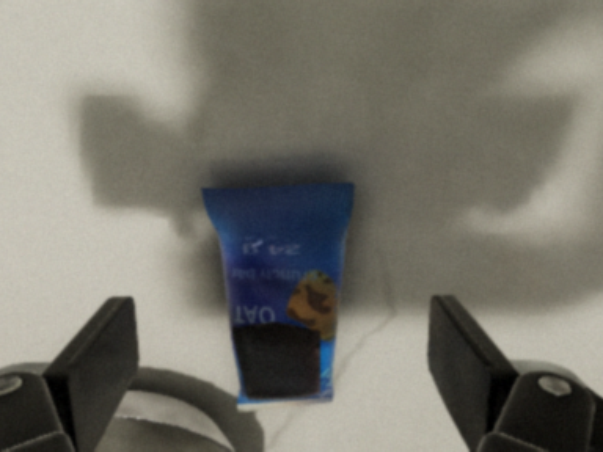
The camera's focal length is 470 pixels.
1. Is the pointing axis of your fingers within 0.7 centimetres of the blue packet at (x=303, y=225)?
Nope
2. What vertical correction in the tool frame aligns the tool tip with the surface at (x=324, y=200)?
Up 2.6 centimetres
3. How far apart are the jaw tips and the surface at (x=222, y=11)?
8.6 centimetres
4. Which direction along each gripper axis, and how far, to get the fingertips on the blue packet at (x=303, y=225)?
Right 0.6 centimetres, then up 1.7 centimetres, then forward 3.3 centimetres
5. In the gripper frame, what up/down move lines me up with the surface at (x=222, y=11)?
Up 8.2 centimetres
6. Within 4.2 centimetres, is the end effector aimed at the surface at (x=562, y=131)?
Nope
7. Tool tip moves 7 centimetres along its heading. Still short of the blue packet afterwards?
Nope
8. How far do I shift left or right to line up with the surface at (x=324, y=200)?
Right 1.3 centimetres
